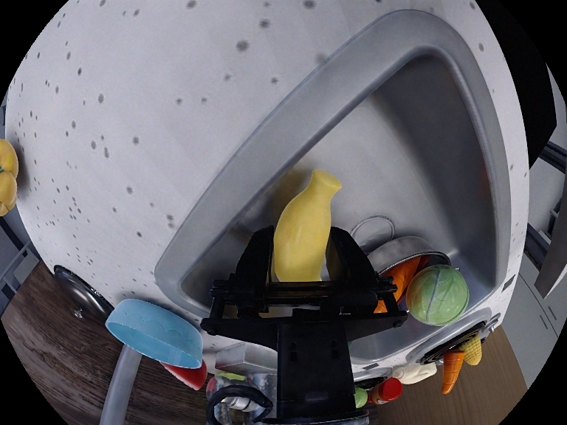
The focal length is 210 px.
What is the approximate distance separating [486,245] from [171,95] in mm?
204

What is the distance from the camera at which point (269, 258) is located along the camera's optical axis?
0.107m

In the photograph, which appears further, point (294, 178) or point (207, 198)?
point (294, 178)

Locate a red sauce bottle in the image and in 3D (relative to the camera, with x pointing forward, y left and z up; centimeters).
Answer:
(376, 396), at (20.0, -13.8, -27.3)

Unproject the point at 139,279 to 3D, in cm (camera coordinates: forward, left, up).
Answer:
(10.0, 8.6, -4.0)

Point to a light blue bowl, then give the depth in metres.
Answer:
(134,326), 0.086 metres

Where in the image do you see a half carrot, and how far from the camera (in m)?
(449,369), 0.147 m

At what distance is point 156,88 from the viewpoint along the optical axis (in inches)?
1.92

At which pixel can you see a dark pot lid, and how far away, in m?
(80, 298), 0.110 m

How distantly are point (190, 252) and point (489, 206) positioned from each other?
156mm

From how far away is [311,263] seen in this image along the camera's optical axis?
0.373 feet

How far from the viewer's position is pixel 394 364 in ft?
0.715

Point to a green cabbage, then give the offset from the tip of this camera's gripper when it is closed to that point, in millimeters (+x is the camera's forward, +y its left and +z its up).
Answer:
(442, 292), offset (-25, -104, -39)

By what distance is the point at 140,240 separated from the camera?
3.25 inches

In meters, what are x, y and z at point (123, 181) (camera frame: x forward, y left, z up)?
(0.066, 0.064, 0.012)

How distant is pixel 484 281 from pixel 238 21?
0.883ft

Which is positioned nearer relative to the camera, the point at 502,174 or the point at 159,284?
the point at 502,174

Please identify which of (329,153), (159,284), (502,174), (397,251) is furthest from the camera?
(397,251)

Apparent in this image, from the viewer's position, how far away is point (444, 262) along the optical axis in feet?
0.464

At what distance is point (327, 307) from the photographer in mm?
83

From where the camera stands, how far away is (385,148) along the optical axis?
0.406 ft

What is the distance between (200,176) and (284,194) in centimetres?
8.3
